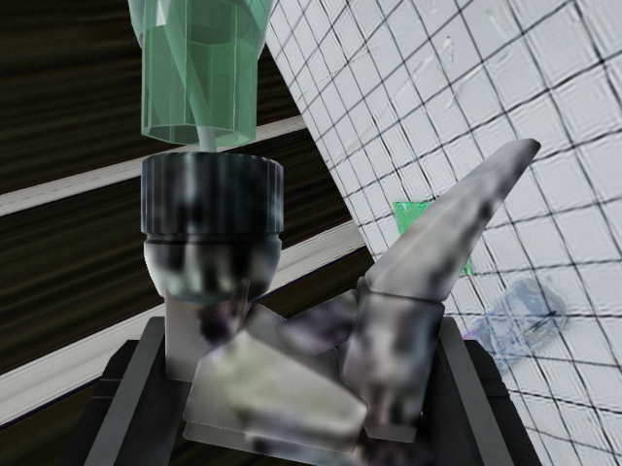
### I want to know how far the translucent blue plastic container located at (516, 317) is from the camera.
387mm

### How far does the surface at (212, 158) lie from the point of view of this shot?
76mm

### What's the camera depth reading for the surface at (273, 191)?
85mm

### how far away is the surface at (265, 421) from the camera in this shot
84mm

